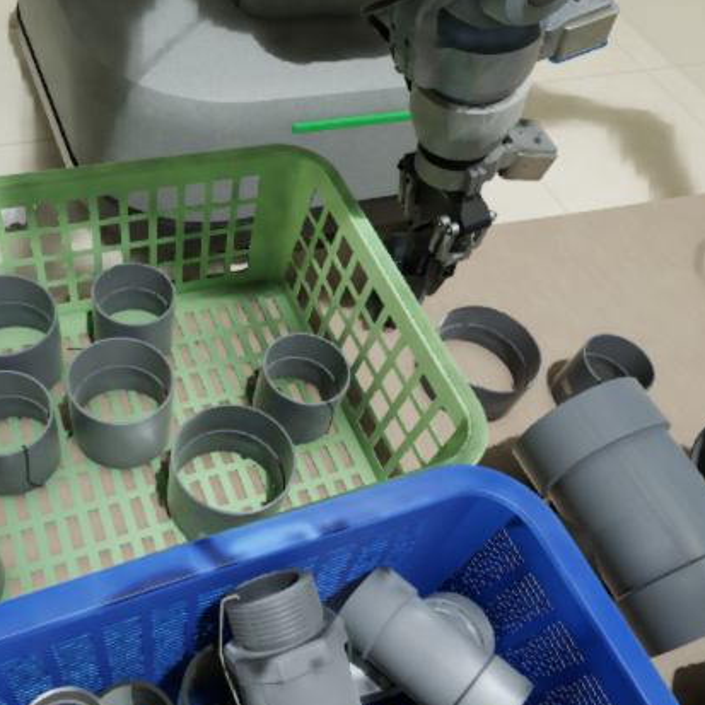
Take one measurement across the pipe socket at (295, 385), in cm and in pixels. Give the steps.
Physical span ~ 6.9 cm
Endpoints: (260, 370), (339, 404)
Apparent span = sqrt((339 - 260)**2 + (404 - 370)**2) = 86 px
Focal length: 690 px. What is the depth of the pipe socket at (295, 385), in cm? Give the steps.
Distance = focal length * physical span / apparent span = 690 * 6.9 / 86 = 55.4 cm
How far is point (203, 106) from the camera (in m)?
0.70
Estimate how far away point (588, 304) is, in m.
0.76
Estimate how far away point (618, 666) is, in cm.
37.5
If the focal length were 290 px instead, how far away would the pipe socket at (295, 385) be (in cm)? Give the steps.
Distance = focal length * physical span / apparent span = 290 * 6.9 / 86 = 23.3 cm
